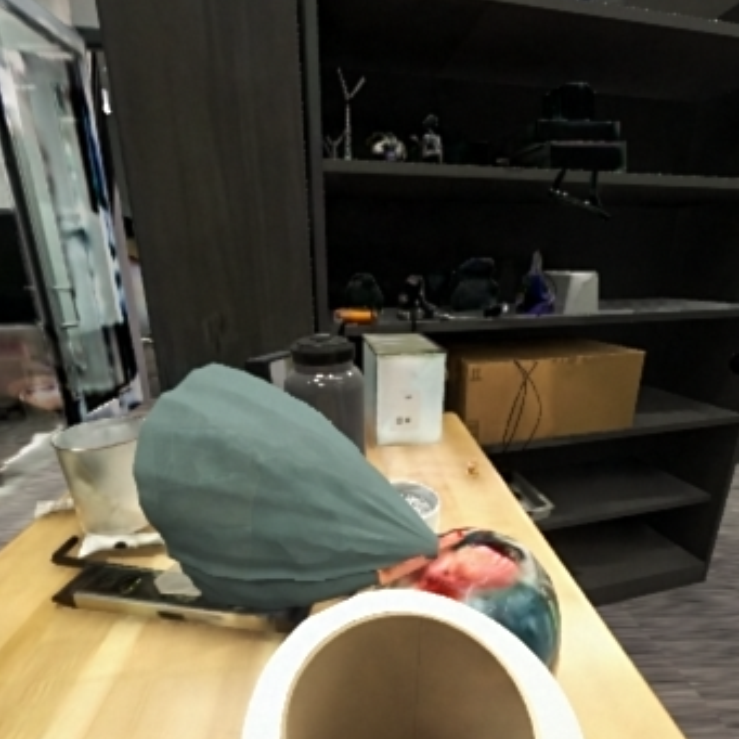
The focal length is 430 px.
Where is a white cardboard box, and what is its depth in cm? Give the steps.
Position in the image: (389, 393)
Edge pixels: (399, 446), (404, 355)
Apparent size = √((404 - 399)² + (446 - 355)²) = 91 px
Actual size ≈ 15.1 cm
Depth = focal length × actual size / apparent size = 430 × 15.1 / 91 = 71.4 cm
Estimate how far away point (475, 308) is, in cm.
136.2
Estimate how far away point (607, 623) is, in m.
1.585
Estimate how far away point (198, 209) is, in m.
0.948
